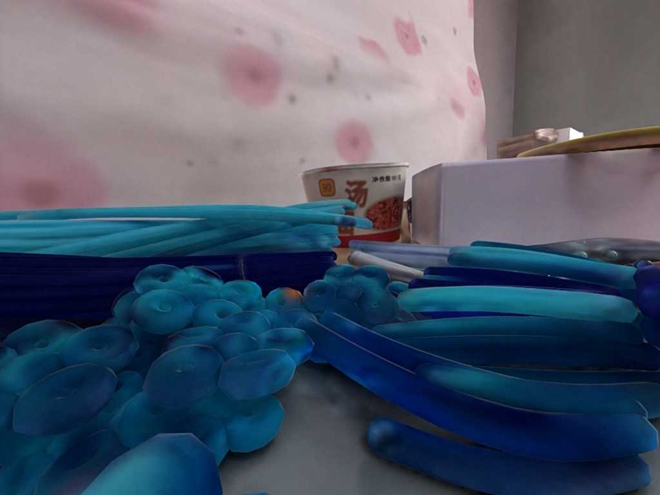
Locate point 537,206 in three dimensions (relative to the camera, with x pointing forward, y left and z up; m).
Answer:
(0.186, -0.141, 0.028)

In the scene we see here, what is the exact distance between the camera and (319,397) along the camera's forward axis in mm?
74

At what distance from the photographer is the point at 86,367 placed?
5.8cm

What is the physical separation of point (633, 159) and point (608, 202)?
29 millimetres

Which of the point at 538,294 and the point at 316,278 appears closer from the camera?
the point at 538,294

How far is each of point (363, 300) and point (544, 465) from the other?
0.185ft

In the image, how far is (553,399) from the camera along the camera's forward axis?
0.168 feet

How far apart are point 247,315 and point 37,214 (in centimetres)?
20.4

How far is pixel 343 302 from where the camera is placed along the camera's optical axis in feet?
0.311

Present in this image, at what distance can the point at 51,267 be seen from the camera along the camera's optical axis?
11.7 centimetres

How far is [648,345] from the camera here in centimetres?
6.7

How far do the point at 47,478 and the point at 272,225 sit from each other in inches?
5.92

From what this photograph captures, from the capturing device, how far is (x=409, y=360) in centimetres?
6.0

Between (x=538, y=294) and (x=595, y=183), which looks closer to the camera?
(x=538, y=294)

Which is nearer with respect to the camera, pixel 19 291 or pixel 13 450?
pixel 13 450

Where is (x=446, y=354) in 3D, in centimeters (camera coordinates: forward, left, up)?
(6.7, -2.8, -2.6)

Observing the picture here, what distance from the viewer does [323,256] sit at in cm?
15.0

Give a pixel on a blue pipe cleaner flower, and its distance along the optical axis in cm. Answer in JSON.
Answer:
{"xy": [242, 347], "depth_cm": 6.3}
